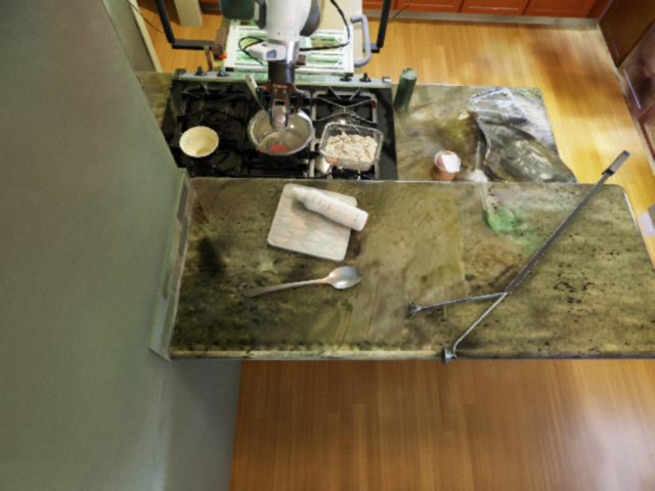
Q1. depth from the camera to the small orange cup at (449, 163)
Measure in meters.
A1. 1.33m.

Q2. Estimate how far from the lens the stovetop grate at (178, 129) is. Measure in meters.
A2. 1.43m.

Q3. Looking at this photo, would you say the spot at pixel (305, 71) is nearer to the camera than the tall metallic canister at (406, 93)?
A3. No.

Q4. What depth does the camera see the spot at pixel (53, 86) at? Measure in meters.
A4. 0.53m.

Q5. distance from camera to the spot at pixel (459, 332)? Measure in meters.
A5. 1.02m.

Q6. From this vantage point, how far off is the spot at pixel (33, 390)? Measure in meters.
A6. 0.51m.

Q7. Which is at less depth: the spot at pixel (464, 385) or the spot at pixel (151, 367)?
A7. The spot at pixel (151, 367).

